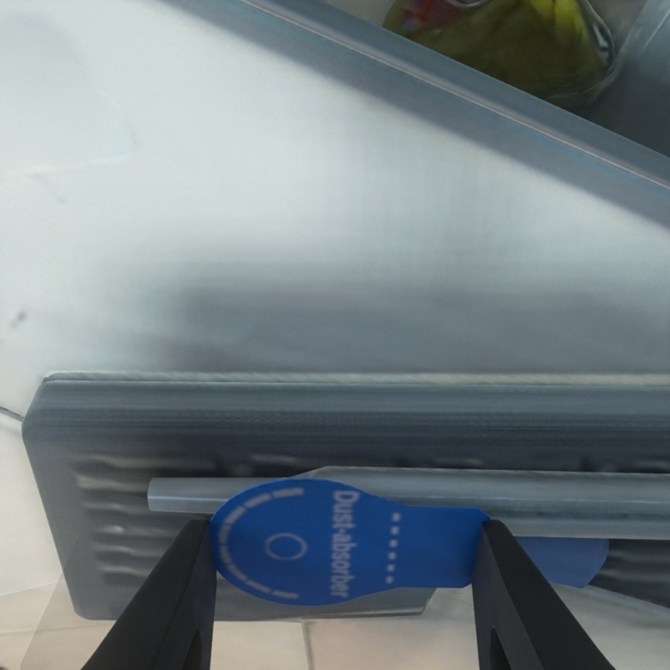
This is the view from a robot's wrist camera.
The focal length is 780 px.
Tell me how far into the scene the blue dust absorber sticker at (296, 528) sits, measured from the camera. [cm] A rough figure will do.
11
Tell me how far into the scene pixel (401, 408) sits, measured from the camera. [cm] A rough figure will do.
15
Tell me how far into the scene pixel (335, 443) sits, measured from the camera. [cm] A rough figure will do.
14
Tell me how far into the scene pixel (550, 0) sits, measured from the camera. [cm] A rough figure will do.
81
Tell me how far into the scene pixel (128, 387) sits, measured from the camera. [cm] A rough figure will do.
15
